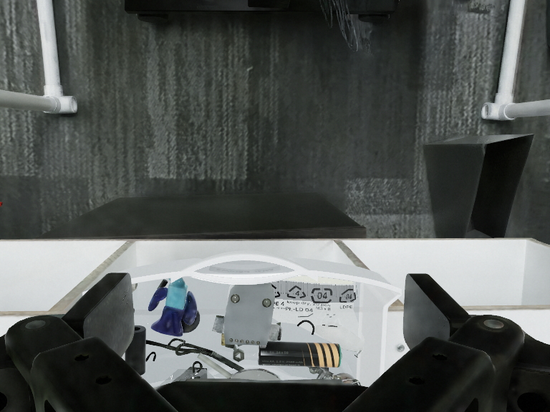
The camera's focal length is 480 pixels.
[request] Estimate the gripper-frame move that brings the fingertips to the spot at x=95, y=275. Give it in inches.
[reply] Move 7.5 in left, 4.5 in down and 13.5 in forward.
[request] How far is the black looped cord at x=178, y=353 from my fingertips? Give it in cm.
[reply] Estimated at 15.0 cm.
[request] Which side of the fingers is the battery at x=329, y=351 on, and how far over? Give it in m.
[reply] It comes to 0.034 m right.
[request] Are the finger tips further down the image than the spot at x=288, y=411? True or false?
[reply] False.
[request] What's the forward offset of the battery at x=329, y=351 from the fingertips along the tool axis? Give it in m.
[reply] It's 0.110 m.
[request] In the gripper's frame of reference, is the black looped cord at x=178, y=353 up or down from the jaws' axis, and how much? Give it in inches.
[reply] Shift 3.3 in down.
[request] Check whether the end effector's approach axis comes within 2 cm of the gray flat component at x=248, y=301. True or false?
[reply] False.
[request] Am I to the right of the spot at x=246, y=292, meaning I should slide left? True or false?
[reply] True.
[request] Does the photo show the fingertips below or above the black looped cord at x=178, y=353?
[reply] In the photo, the fingertips are above the black looped cord at x=178, y=353.
